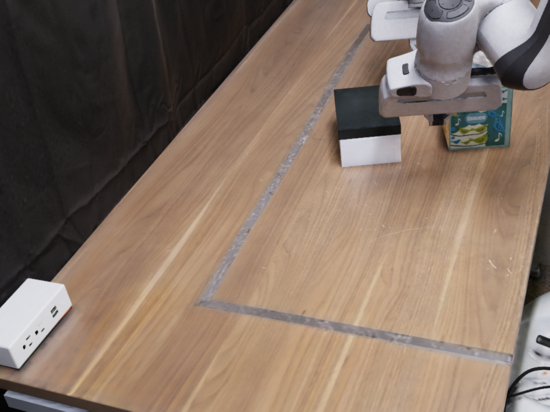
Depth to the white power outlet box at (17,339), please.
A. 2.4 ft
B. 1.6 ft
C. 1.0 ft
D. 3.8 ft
D. 3.8 ft
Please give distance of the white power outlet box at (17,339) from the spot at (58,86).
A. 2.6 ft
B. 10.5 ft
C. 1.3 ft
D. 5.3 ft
C. 1.3 ft
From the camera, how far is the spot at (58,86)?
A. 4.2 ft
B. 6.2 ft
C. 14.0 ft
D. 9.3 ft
A. 4.2 ft
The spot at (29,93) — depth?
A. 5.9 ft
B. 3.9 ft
B. 3.9 ft
